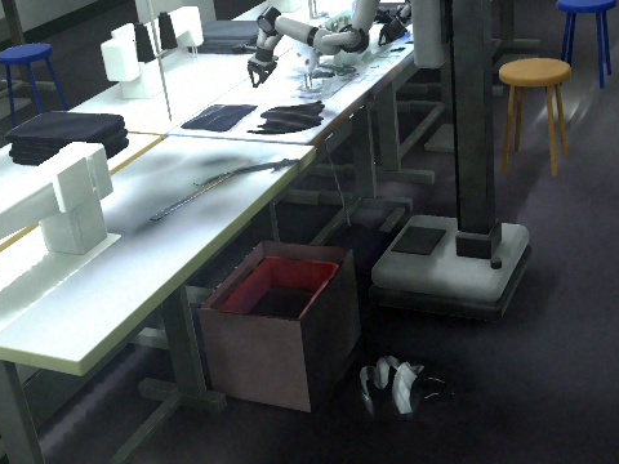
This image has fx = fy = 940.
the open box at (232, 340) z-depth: 3.0m
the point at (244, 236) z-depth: 4.1m
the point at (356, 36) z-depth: 2.9m
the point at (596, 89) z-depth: 5.3m
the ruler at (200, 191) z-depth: 2.7m
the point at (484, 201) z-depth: 3.2m
